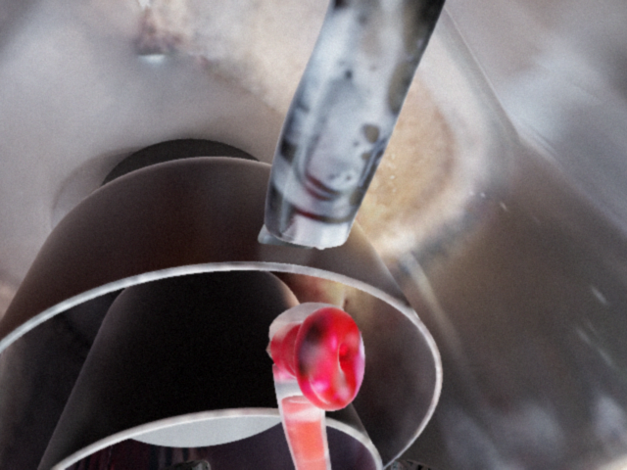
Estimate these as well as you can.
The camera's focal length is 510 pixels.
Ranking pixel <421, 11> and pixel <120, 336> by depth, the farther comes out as pixel <120, 336>.
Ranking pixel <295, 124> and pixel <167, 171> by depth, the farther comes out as pixel <167, 171>.
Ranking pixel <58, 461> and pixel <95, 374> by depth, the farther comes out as pixel <95, 374>.
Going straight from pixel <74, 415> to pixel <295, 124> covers 136 mm.
